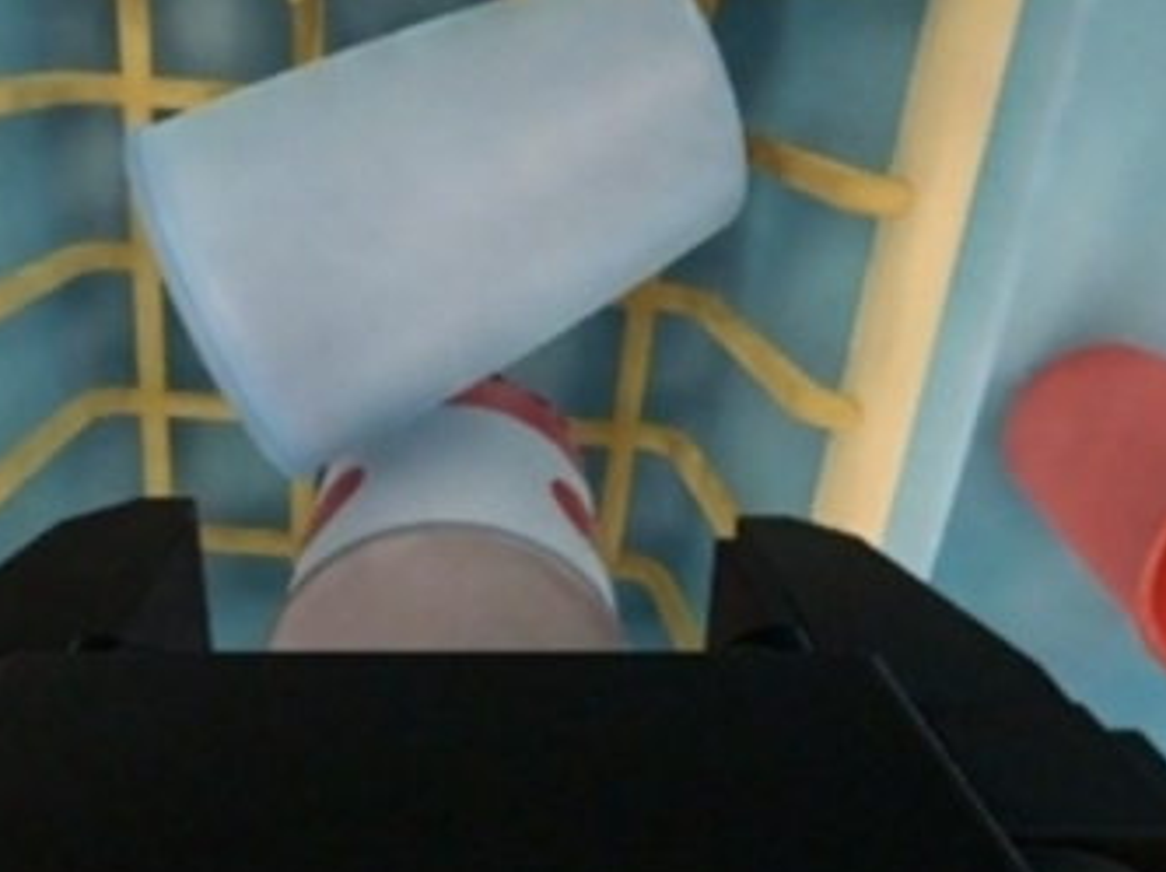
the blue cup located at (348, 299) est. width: 4 cm.
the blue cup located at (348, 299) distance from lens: 12 cm.
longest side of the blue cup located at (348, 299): 7 cm.
